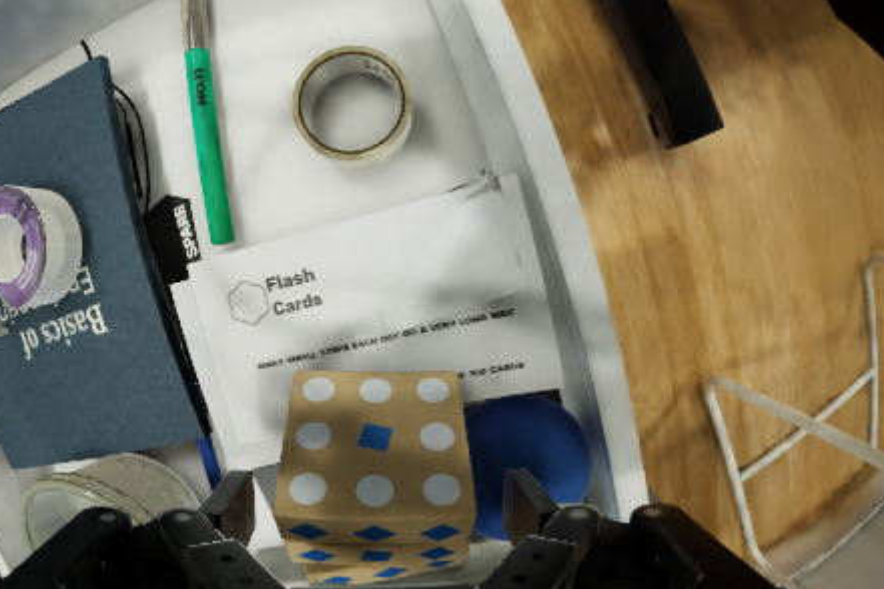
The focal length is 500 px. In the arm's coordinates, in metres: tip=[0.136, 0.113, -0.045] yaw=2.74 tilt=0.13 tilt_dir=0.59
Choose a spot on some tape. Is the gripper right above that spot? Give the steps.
Tape: pixel (15, 209)
Spot straight below the gripper: (381, 469)
Offset right in the picture ≈ -0.151 m
Offset up in the picture ≈ 0.097 m
Picture right, in the arm's axes = (cos(yaw), sin(yaw)) = (cos(2.74), sin(2.74)) = (-0.920, 0.391)
Picture up, in the arm's axes = (-sin(yaw), cos(yaw)) = (-0.391, -0.920)
Move = offset right · picture right + offset up · picture up = -0.151 · (-0.920, 0.391) + 0.097 · (-0.391, -0.920) = (0.101, -0.148) m
New position = tip + move = (0.136, 0.113) + (0.101, -0.148) = (0.237, -0.035) m
Length of the move = √(0.101² + (-0.148)²) = 0.179 m
Lined up (within 0.02 m)? 0.179 ≥ 0.02, so no
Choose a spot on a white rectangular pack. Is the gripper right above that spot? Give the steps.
White rectangular pack: pixel (329, 313)
Spot straight below the gripper: (381, 469)
Offset right in the picture ≈ -0.021 m
Offset up in the picture ≈ 0.056 m
Picture right, in the arm's axes = (cos(yaw), sin(yaw)) = (cos(2.74), sin(2.74)) = (-0.920, 0.391)
Picture up, in the arm's axes = (-sin(yaw), cos(yaw)) = (-0.391, -0.920)
Move = offset right · picture right + offset up · picture up = -0.021 · (-0.920, 0.391) + 0.056 · (-0.391, -0.920) = (-0.003, -0.060) m
New position = tip + move = (0.136, 0.113) + (-0.003, -0.060) = (0.133, 0.053) m
Length of the move = √((-0.003)² + (-0.060)²) = 0.060 m
Lined up (within 0.02 m)? 0.060 ≥ 0.02, so no
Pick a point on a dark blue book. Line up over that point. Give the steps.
Dark blue book: pixel (35, 379)
Spot straight below the gripper: (381, 469)
Offset right in the picture ≈ -0.167 m
Offset up in the picture ≈ 0.016 m
Picture right, in the arm's axes = (cos(yaw), sin(yaw)) = (cos(2.74), sin(2.74)) = (-0.920, 0.391)
Picture up, in the arm's axes = (-sin(yaw), cos(yaw)) = (-0.391, -0.920)
Move = offset right · picture right + offset up · picture up = -0.167 · (-0.920, 0.391) + 0.016 · (-0.391, -0.920) = (0.147, -0.080) m
New position = tip + move = (0.136, 0.113) + (0.147, -0.080) = (0.283, 0.033) m
Length of the move = √(0.147² + (-0.080)²) = 0.167 m
Already lined up (within 0.02 m)? 0.167 ≥ 0.02, so no
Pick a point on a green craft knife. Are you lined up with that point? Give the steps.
Green craft knife: pixel (215, 221)
Spot straight below the gripper: (381, 469)
Offset right in the picture ≈ -0.075 m
Offset up in the picture ≈ 0.091 m
Picture right, in the arm's axes = (cos(yaw), sin(yaw)) = (cos(2.74), sin(2.74)) = (-0.920, 0.391)
Picture up, in the arm's axes = (-sin(yaw), cos(yaw)) = (-0.391, -0.920)
Move = offset right · picture right + offset up · picture up = -0.075 · (-0.920, 0.391) + 0.091 · (-0.391, -0.920) = (0.033, -0.113) m
New position = tip + move = (0.136, 0.113) + (0.033, -0.113) = (0.169, 0.000) m
Length of the move = √(0.033² + (-0.113)²) = 0.118 m
Lined up (within 0.02 m)? 0.118 ≥ 0.02, so no
